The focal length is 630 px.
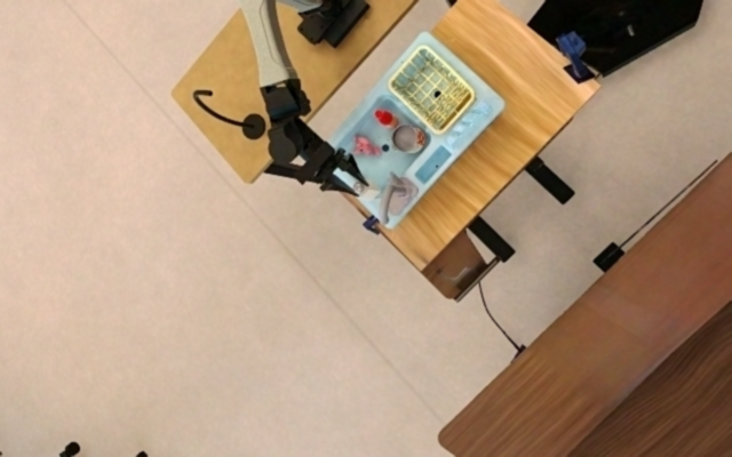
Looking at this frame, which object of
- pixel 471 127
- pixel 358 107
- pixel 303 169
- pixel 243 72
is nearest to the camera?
pixel 303 169

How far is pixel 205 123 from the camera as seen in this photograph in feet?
5.901

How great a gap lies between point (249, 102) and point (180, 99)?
0.232m

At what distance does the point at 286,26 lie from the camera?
1.713 m

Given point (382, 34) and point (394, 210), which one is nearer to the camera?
point (394, 210)

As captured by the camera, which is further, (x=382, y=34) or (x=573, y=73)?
(x=382, y=34)

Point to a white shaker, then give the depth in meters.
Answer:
[363, 190], 1.341 meters

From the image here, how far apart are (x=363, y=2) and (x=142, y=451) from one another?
6.732ft

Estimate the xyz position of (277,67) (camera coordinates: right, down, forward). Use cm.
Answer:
(-17.1, -31.1, 122.1)

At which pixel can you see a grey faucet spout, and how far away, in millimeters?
[387, 194], 1323 millimeters

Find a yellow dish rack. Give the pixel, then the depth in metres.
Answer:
(453, 119), 1.429 metres

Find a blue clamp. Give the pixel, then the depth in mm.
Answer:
(579, 74), 1401 mm

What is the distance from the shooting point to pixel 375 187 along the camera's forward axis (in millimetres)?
1385

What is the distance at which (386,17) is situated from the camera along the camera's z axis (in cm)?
161.5

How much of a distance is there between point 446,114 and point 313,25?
439 mm

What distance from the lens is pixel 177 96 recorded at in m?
1.832

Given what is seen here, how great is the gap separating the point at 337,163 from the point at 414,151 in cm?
31.3

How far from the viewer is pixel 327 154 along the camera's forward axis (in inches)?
47.15

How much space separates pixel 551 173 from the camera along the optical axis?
2.056 m

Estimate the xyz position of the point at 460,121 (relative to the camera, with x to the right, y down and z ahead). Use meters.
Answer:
(0.214, -0.242, 1.432)

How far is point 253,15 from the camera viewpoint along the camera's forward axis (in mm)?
1212
